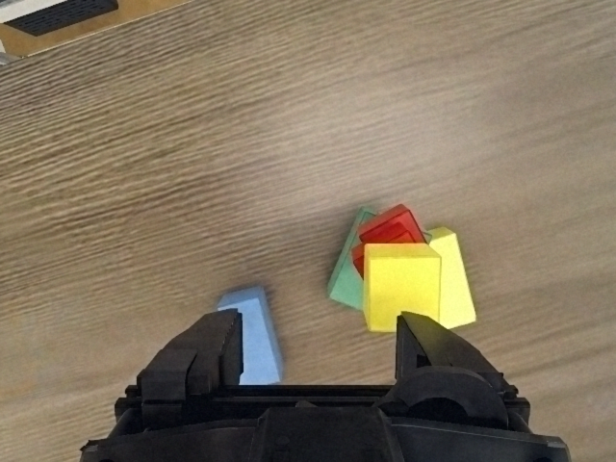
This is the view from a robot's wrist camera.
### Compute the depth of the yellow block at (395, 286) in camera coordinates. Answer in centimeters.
18.6 centimetres

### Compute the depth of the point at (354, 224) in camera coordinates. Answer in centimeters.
32.0 centimetres

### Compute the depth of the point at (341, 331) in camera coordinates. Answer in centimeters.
34.3 centimetres

